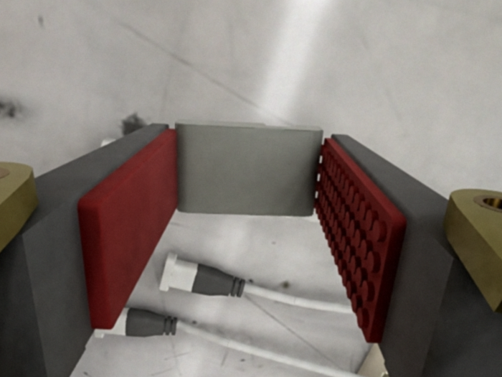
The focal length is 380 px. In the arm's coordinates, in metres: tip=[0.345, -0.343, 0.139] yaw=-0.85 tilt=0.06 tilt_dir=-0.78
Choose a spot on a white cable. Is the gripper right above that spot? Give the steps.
White cable: pixel (193, 279)
Going straight down, the gripper lands at: (243, 132)
Offset right in the image ≈ -0.020 m
Offset up in the image ≈ -0.069 m
Image right, in the arm's axes = (cos(yaw), sin(yaw)) = (cos(-0.85), sin(-0.85)) = (0.660, -0.751)
Image up, in the arm's axes = (-sin(yaw), cos(yaw)) = (0.751, 0.660)
Move = offset right × image right + offset up × image up = -0.020 × (0.660, -0.751) + (-0.069) × (0.751, 0.660) = (-0.065, -0.031) m
New position = tip + move = (0.345, -0.343) + (-0.065, -0.031) = (0.280, -0.374) m
Distance to move = √((-0.065)² + (-0.031)²) = 0.072 m
Lined up (within 0.02 m)? 0.072 ≥ 0.02, so no
